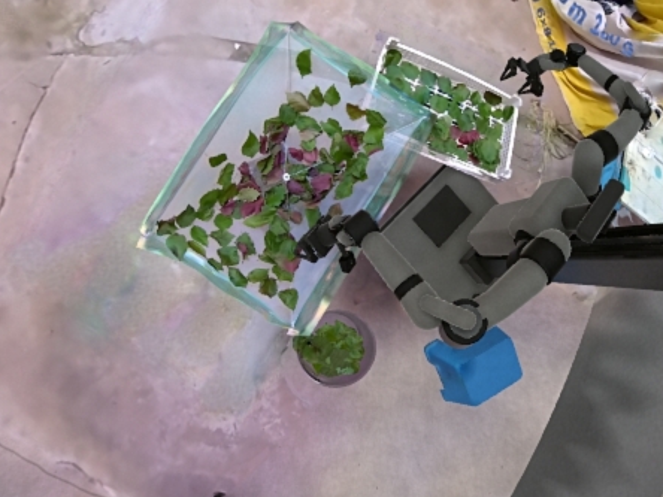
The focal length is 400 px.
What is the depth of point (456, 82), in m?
1.457
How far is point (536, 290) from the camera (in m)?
0.728
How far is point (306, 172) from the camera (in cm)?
126.2
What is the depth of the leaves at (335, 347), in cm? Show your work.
Actual size ~ 23.8 cm
Edges: (300, 353), (362, 344)
Apparent size = sqrt((362 - 300)**2 + (353 - 344)**2) = 63 px
Depth = focal length * actual size / apparent size = 400 * 23.8 / 63 = 151.1 cm
